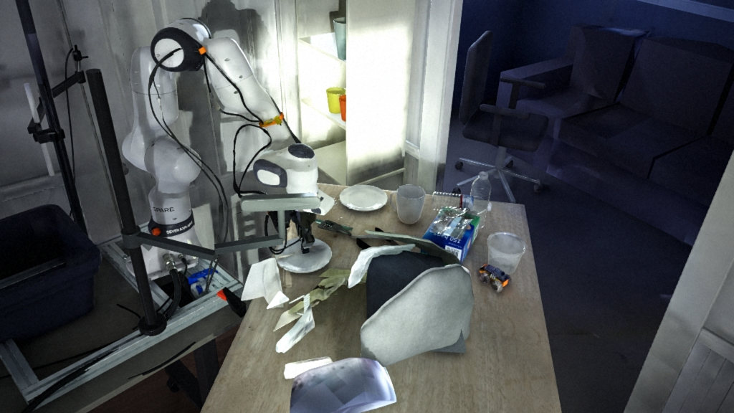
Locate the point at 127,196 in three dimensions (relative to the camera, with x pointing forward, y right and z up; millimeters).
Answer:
(1230, -538, 22)

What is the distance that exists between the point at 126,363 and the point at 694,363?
1552 millimetres

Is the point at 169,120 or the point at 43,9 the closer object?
the point at 169,120

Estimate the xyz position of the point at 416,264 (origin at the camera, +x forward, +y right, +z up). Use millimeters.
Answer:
(1318, 118, -139)

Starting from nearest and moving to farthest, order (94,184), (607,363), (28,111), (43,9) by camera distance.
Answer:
1. (43,9)
2. (28,111)
3. (94,184)
4. (607,363)

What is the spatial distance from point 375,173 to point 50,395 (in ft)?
4.41

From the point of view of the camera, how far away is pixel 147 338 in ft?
4.68

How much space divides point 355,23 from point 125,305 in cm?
114.4

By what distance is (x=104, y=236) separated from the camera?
7.202ft

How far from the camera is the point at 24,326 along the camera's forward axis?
1408 millimetres

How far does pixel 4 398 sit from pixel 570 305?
2.48 metres

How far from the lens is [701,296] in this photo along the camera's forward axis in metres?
1.46

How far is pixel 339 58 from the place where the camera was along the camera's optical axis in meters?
1.92

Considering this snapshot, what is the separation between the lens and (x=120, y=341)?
4.615ft

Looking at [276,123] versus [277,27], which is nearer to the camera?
[276,123]

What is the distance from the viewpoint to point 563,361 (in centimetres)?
254.9

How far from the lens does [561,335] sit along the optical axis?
2689 mm
